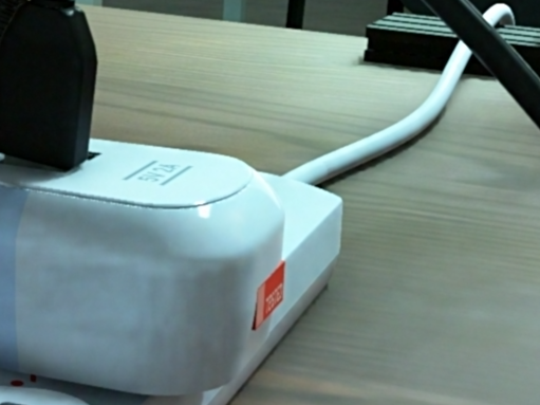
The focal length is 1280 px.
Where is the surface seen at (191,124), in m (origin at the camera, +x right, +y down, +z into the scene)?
(-0.032, -0.032, 0.531)

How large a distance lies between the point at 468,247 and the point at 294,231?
93 millimetres

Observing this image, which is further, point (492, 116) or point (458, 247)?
point (492, 116)

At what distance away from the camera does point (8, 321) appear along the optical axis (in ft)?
0.739

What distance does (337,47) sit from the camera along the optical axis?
727 mm

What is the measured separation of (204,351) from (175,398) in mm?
25

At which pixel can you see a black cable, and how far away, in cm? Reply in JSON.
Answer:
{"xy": [448, 8], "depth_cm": 16.7}

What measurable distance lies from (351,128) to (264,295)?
1.020 feet

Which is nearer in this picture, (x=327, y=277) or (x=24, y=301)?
(x=24, y=301)

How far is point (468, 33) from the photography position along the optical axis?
0.166 m

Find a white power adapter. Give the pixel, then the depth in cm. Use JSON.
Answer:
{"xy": [128, 312], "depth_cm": 21.7}

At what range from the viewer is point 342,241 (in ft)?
1.296

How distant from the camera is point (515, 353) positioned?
1.043 feet

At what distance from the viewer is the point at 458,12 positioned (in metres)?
0.166

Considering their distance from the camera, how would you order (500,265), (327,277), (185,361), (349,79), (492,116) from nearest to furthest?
(185,361)
(327,277)
(500,265)
(492,116)
(349,79)

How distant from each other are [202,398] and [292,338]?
66 mm

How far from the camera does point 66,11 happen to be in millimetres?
224

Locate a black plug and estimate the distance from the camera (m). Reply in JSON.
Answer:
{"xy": [26, 111], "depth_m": 0.230}

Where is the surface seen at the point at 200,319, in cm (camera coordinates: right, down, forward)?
(-1.2, 2.0, 21.8)

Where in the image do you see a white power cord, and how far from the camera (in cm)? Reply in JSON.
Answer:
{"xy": [349, 157], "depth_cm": 46.5}

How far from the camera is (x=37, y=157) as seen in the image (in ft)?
0.761
